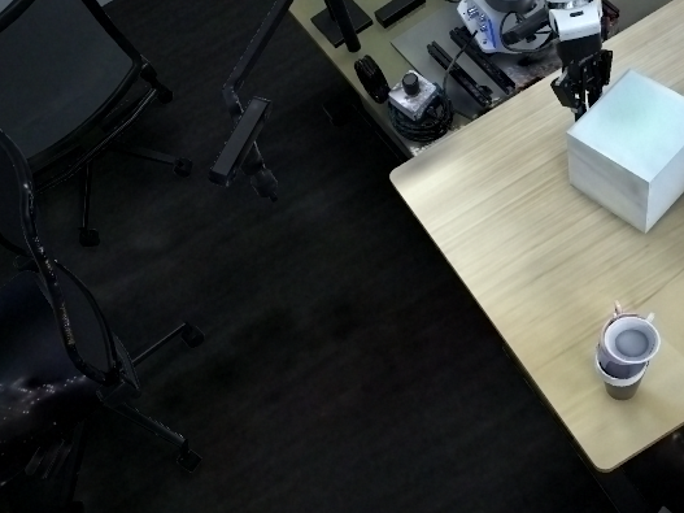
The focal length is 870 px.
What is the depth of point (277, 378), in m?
2.553
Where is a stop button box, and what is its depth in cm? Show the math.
Position in the image: (423, 104)
Opposite edges: (397, 83), (437, 115)
Apparent span = √((437 - 397)² + (115 - 83)²) = 51 px
Actual span ≈ 10.7 cm
Depth = focal length × actual span / apparent span = 870 × 10.7 / 51 = 182.5 cm
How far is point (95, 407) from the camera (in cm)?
214.7
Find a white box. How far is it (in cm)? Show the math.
Position in the image: (628, 127)
Opposite edges: (600, 204), (673, 90)
Apparent span = √((673 - 600)² + (204 - 90)²) = 135 px
Actual span ≈ 22.6 cm
Depth = focal length × actual span / apparent span = 870 × 22.6 / 135 = 145.6 cm
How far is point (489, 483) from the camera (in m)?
2.270
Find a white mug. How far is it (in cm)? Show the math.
Position in the image: (635, 340)
Opposite edges: (605, 345), (659, 335)
Apparent span = √((659 - 605)² + (345 - 335)²) = 55 px
Actual span ≈ 7.1 cm
Depth = focal length × actual span / apparent span = 870 × 7.1 / 55 = 112.3 cm
